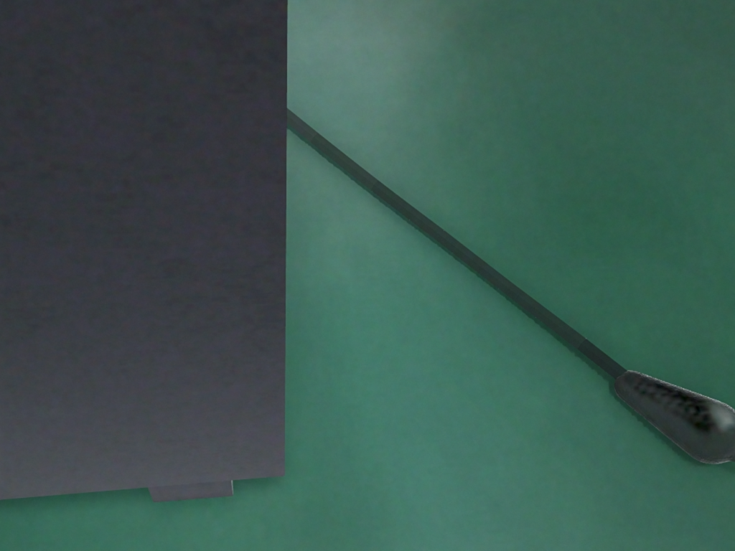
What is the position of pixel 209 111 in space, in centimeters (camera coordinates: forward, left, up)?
(15.4, 2.8, 2.9)

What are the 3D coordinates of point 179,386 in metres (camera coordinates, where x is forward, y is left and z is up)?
(0.243, 0.052, -0.031)

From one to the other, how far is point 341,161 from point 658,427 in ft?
0.62

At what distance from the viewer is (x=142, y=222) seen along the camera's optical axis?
0.587 ft

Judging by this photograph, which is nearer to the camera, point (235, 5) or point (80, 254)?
point (235, 5)

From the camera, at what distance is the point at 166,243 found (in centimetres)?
18.6

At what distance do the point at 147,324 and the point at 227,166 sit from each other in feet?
0.20

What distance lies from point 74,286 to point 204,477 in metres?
0.13

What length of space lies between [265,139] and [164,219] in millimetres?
31

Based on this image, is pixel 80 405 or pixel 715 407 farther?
pixel 715 407

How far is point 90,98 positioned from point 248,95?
0.03 meters

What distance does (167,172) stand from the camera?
167 millimetres

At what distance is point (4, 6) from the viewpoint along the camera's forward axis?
131mm

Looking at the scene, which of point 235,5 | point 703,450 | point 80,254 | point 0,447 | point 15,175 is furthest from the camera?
point 703,450

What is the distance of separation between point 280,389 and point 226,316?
46 mm

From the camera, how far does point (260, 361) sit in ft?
0.78

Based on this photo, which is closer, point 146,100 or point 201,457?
point 146,100

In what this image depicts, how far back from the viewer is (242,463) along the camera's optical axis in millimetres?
297

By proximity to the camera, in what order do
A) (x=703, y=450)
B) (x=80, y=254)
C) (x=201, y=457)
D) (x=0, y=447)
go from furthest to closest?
(x=703, y=450) > (x=201, y=457) > (x=0, y=447) > (x=80, y=254)

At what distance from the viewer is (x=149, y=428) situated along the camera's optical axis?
265 mm

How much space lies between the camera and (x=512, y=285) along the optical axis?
39.3cm

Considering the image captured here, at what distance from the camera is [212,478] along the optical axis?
0.31 meters

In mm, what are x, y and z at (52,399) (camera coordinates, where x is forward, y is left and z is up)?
(241, 87, -34)
